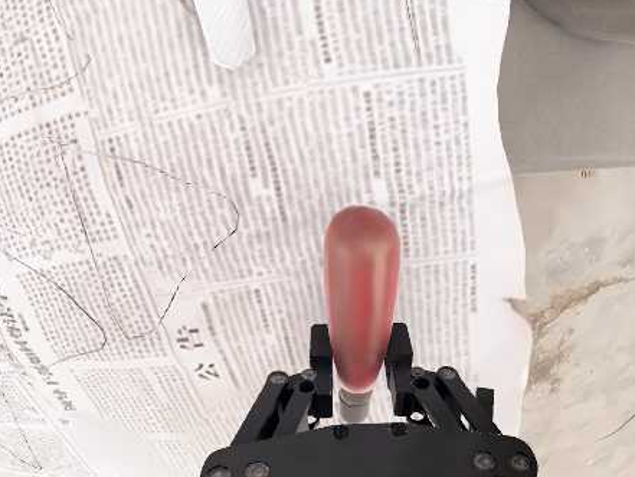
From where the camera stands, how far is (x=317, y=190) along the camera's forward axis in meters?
0.16

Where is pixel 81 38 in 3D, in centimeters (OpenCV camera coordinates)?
(-8.5, -7.1, 13.3)

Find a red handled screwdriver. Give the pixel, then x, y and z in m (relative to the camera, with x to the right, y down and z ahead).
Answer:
(365, 296), at (0.014, 0.017, 0.133)

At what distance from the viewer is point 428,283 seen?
17.2 centimetres

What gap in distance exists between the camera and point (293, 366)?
199 mm

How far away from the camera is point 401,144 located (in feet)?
0.48

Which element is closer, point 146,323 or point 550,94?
point 146,323

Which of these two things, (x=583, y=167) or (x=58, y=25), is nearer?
(x=58, y=25)

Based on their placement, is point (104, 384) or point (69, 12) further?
point (104, 384)

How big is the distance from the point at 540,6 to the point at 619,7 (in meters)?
0.08

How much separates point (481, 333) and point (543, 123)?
0.33 meters

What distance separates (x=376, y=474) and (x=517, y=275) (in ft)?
0.34

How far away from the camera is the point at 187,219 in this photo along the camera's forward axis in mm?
163

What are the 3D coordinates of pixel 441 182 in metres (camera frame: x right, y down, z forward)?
(0.044, -0.020, 0.153)

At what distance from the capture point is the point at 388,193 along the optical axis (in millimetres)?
157

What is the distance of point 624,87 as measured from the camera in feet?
1.27

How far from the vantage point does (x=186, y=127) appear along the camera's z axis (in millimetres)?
149

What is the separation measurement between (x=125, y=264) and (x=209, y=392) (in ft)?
0.25
